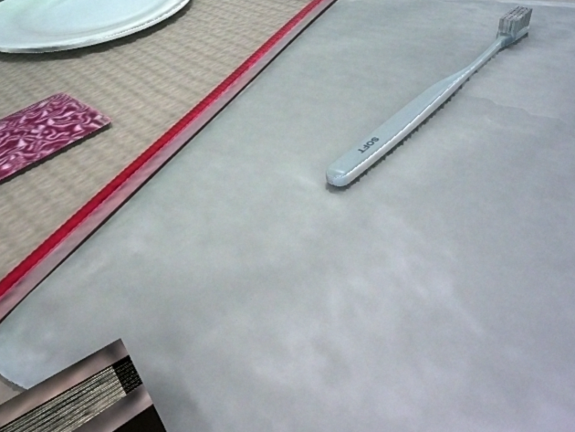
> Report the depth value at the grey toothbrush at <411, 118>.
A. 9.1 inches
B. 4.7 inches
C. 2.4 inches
A
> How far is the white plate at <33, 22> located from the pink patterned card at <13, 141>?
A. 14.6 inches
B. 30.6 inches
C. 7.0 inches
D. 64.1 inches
C
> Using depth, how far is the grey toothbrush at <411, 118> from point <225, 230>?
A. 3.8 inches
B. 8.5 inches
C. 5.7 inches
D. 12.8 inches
A
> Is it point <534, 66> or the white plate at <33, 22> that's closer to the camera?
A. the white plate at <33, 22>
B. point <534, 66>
B
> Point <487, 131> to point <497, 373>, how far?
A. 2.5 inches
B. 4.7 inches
B
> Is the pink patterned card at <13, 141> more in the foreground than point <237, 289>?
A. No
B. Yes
A
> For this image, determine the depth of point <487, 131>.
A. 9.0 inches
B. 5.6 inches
A
